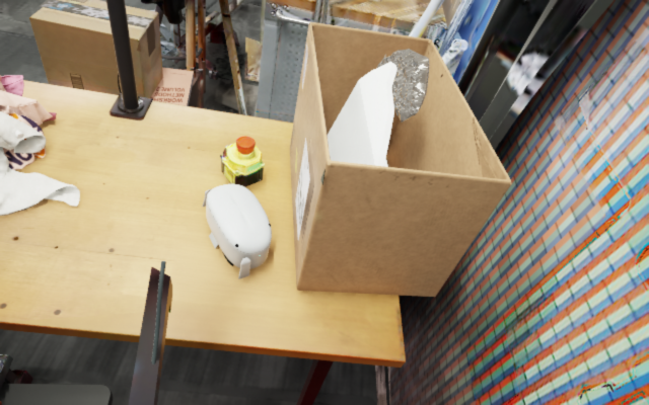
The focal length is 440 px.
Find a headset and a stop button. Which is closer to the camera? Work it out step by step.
Headset: at (244, 232), depth ≈ 76.2 cm
Stop button: at (241, 165), depth ≈ 87.7 cm
Compare the depths: 76.2 < 87.7
Closer: headset
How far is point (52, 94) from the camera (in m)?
1.015
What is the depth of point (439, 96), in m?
0.824
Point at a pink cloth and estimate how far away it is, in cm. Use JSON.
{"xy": [8, 82], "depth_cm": 88.0}
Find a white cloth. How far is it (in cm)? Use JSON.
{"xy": [11, 197], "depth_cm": 79.7}
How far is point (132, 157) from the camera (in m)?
0.932
